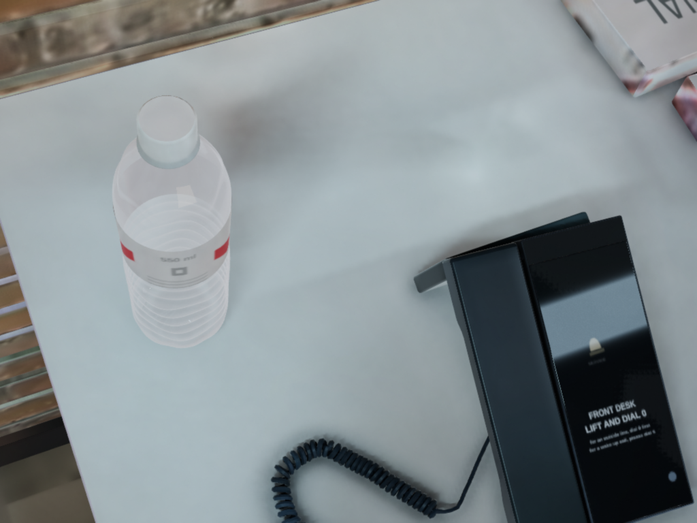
**So how far is the black coiled phone cord located at (339, 457) from the black telephone located at (563, 282)?
[a] 381 mm
[b] 41 mm
[c] 182 mm
[d] 87 mm**
[c]

**depth of the clear water bottle located at (180, 215)
[a] 1760 mm
[b] 2999 mm
[c] 606 mm
[d] 1033 mm**
[c]

**For this image, determine the depth of the black coiled phone cord located at (339, 457).
[a] 1166 mm
[b] 726 mm**
[b]

**How far off is the clear water bottle located at (180, 215) from the point at (619, 229)?
[a] 106 mm
[b] 288 mm
[c] 175 mm**
[b]

**In the actual world, the point at (564, 112) is how far from the point at (553, 272)?
[a] 68 mm
[b] 122 mm
[c] 218 mm**
[c]

**Is the point at (619, 229) more distant from the camera than 2000 mm?
[a] Yes
[b] No**
[b]

**Give me the depth of the black telephone located at (563, 282).
[a] 1529 mm
[b] 711 mm**
[b]

**Could you estimate how far the point at (367, 35) is from the camera?
[a] 495 mm
[b] 901 mm**
[b]

